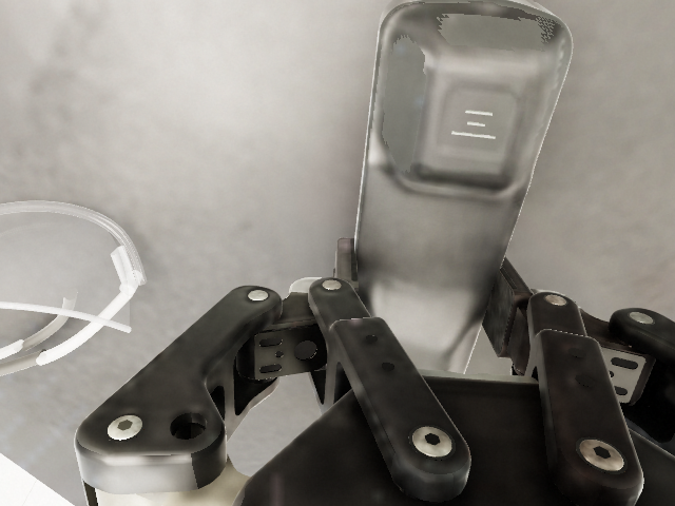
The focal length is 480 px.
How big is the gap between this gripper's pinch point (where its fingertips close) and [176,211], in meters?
0.098

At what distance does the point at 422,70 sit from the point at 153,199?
127 mm

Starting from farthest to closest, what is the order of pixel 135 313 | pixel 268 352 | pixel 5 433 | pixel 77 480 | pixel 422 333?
pixel 77 480
pixel 5 433
pixel 135 313
pixel 422 333
pixel 268 352

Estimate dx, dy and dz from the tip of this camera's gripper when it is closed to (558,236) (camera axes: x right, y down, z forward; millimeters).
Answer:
(64, -10, 28)

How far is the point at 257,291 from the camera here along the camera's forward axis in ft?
0.390

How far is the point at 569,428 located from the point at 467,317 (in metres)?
0.077

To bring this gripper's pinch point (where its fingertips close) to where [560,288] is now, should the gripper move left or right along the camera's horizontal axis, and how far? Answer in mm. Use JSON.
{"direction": "right", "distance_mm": 72}

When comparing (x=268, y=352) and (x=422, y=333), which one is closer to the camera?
(x=268, y=352)

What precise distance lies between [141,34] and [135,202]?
0.217 feet

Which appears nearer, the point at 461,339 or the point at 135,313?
the point at 461,339

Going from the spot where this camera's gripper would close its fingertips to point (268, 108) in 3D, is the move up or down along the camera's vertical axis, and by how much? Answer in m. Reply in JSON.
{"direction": "up", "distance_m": 0.055}

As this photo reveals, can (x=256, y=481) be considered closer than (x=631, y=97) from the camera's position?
Yes

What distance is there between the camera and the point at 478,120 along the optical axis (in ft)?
0.371

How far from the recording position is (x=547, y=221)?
19.5 cm

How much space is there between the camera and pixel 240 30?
6.11 inches

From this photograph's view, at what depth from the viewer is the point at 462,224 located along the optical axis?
137 millimetres

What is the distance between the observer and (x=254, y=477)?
7.3 cm

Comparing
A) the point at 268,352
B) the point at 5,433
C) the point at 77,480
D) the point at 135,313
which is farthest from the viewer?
the point at 77,480

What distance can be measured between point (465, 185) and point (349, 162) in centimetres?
6.7

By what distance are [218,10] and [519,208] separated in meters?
0.111

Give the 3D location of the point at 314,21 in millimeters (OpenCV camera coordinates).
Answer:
(-7, -74, 154)

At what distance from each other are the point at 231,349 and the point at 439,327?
0.253 feet

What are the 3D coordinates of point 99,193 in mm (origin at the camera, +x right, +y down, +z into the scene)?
(-97, -24, 191)

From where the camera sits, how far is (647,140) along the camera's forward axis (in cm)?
17.5

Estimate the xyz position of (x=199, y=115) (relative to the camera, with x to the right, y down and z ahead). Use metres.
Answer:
(-0.050, -0.050, 0.172)

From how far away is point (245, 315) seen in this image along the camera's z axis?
0.109 m

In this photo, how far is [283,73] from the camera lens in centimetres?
16.3
